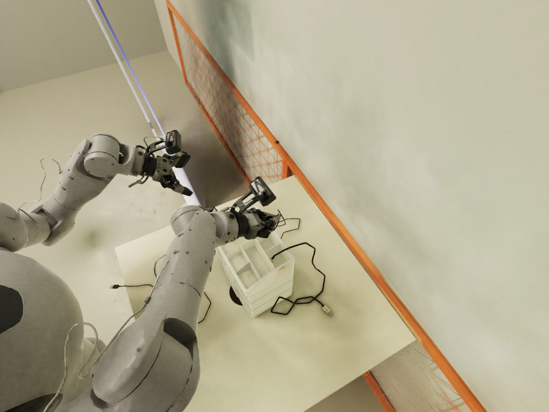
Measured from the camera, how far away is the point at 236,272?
35.90 inches

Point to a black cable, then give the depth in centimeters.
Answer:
[324, 307], 106.9 centimeters

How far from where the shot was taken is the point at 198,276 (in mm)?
546

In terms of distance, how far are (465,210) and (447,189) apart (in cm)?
6.0

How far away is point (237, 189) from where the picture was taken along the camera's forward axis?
2370mm

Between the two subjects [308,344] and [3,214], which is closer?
[3,214]

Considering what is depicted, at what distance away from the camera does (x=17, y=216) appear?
704mm

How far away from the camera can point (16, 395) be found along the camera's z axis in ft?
1.52

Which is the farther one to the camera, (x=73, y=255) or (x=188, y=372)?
(x=73, y=255)

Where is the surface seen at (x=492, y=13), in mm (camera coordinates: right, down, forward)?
(346, -304, 503)

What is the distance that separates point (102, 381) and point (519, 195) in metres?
0.72

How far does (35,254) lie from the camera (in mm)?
2062

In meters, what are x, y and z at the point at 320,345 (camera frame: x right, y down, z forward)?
(0.147, 0.444, 1.008)

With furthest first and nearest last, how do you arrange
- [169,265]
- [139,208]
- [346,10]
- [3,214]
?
1. [139,208]
2. [346,10]
3. [3,214]
4. [169,265]

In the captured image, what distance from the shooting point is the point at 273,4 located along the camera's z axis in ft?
3.62

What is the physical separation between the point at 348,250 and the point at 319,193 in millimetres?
286

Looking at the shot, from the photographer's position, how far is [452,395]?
3.388 feet

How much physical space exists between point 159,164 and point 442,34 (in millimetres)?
740
